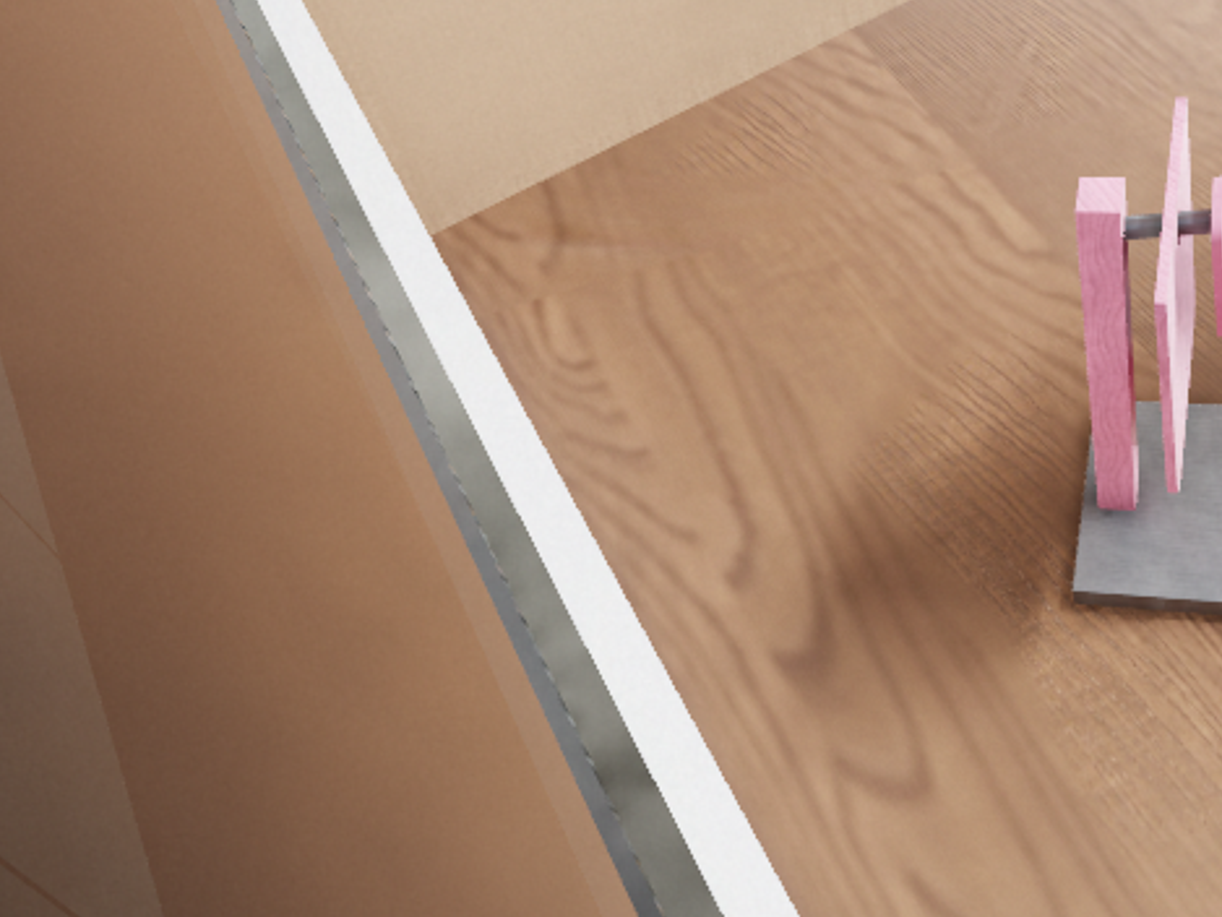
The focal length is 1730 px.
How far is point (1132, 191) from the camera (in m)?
1.108
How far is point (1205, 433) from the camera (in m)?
0.966
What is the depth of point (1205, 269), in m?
1.057
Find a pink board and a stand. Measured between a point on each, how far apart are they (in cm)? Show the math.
Pink board: at (1176, 287), depth: about 77.9 cm
Stand: at (1173, 556), depth: about 92.3 cm
Offset in the image plane: about 13.8 cm
Depth offset = 92.3 - 77.9 = 14.4 cm
Straight-line distance = sqrt(offset in the image plane^2 + depth offset^2) = sqrt(13.8^2 + 14.4^2) = 19.9 cm
